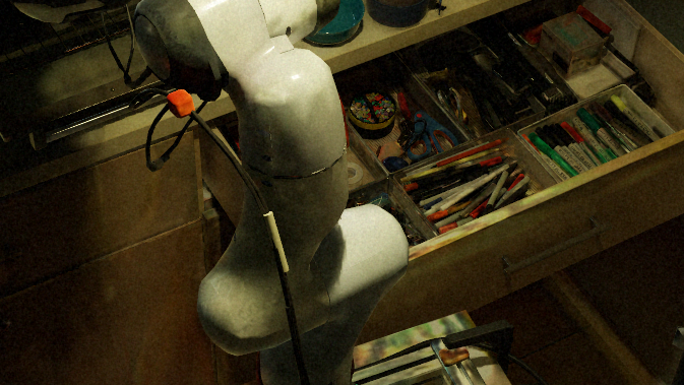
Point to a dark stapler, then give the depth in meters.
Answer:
(478,85), 2.316 meters

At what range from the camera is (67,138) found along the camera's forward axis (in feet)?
6.515

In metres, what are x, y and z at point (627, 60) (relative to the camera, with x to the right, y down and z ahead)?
(0.493, -0.228, 2.352)

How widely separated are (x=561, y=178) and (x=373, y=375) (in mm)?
513

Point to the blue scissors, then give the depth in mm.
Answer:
[435,128], 2268 mm

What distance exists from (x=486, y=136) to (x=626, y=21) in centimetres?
33.4

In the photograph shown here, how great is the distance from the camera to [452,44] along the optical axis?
238.9 cm

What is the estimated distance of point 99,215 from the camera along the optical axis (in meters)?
2.094

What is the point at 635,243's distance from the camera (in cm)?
268.6

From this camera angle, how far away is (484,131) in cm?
230.3

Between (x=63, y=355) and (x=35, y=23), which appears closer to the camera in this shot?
(x=35, y=23)

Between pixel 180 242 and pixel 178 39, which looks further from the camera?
pixel 180 242

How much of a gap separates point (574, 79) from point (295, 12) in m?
1.074

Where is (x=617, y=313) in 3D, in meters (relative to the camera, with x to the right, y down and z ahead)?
(0.576, 0.253, 2.852)

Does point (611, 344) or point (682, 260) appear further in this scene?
point (611, 344)

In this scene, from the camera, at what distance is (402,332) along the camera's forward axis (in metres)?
1.963

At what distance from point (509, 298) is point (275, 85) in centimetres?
175.7

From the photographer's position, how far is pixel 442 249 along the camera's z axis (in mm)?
1940

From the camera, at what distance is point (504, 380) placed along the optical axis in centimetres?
190.9
